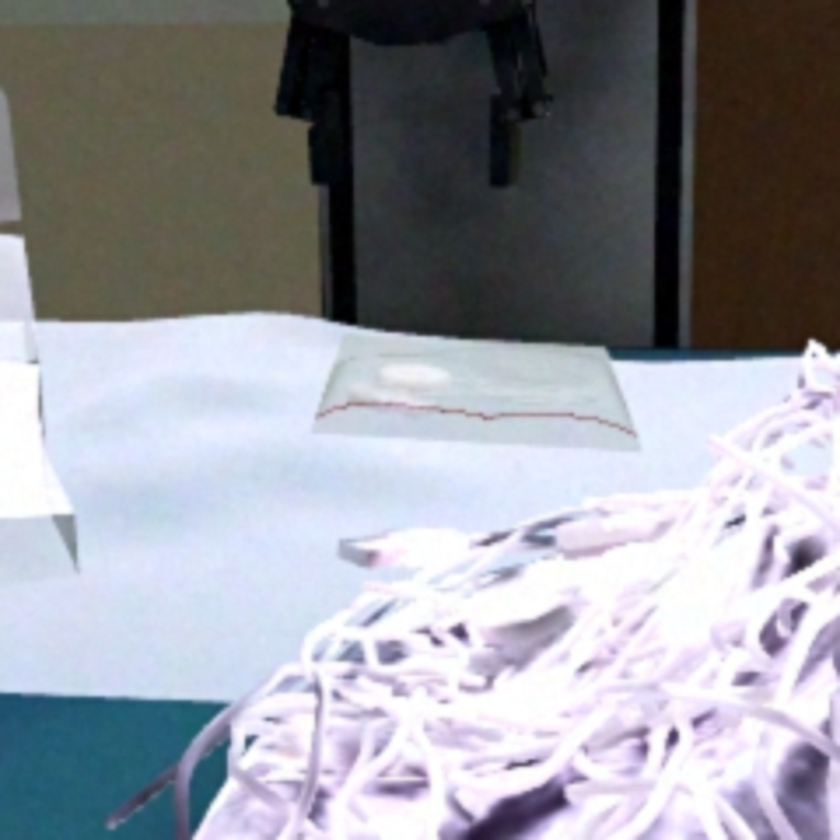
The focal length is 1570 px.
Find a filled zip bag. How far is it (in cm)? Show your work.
Location: (379, 372)
Edge pixels: (326, 383), (625, 399)
Size in the image = sqrt((625 - 326)**2 + (399 - 383)**2) = 299 px
Actual size ~ 11.0 cm
Distance = focal length * actual size / size in the image = 1570 * 11.0 / 299 = 57.8 cm
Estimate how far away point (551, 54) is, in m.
0.91
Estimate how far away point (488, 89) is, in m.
0.92
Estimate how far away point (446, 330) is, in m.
0.95
